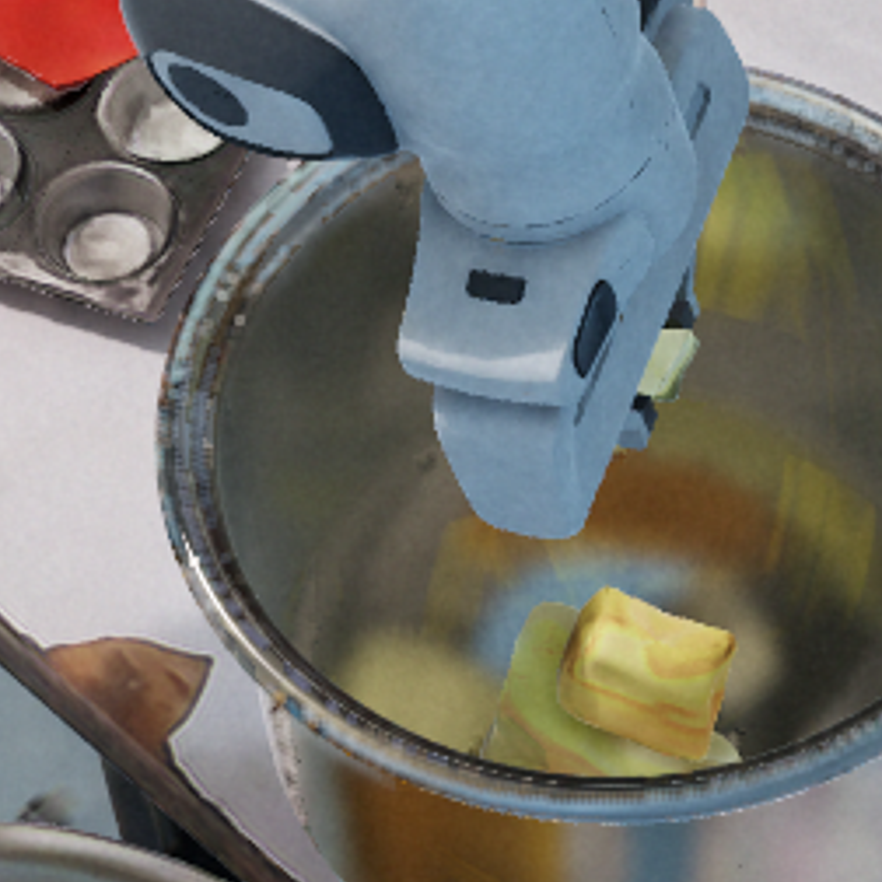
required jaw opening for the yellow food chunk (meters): 0.07
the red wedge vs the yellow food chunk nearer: yellow food chunk
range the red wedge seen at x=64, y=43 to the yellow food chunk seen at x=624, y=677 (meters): 0.52
